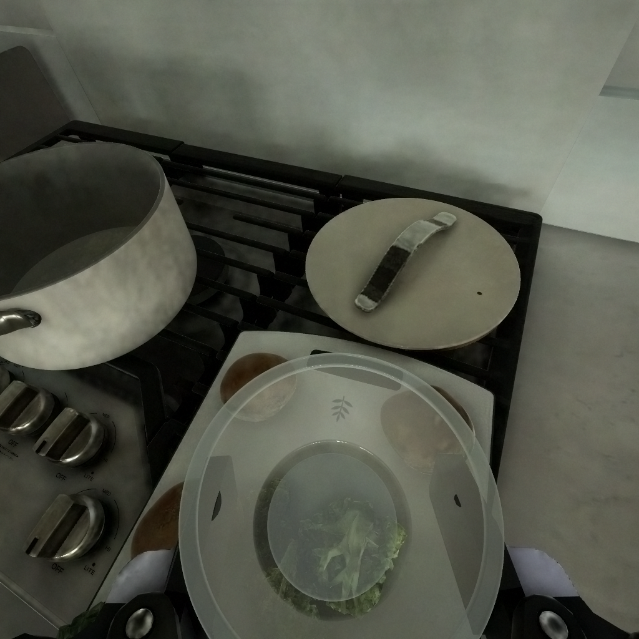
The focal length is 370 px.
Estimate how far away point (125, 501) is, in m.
0.289
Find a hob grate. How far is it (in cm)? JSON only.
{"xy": [261, 167], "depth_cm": 50.7}
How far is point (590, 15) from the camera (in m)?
0.317
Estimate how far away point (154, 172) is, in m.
0.336
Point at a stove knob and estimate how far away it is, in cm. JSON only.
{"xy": [18, 405], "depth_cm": 30.9}
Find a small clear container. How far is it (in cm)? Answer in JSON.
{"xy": [319, 557], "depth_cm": 12.9}
